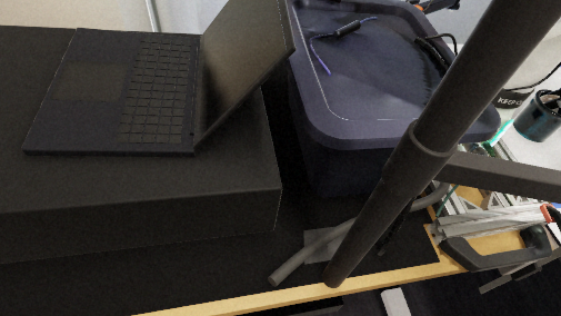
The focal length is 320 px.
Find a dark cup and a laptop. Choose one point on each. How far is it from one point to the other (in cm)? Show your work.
Dark cup: at (541, 125), depth ~ 78.8 cm
Laptop: at (152, 108), depth ~ 46.0 cm
Gap in the image plane ~ 80.4 cm
Depth gap = 78.8 - 46.0 = 32.8 cm
Straight-line distance = sqrt(gap in the image plane**2 + depth gap**2) = sqrt(80.4**2 + 32.8**2) = 86.8 cm
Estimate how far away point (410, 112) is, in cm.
47.7
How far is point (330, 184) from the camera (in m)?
0.554
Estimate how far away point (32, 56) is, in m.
0.495
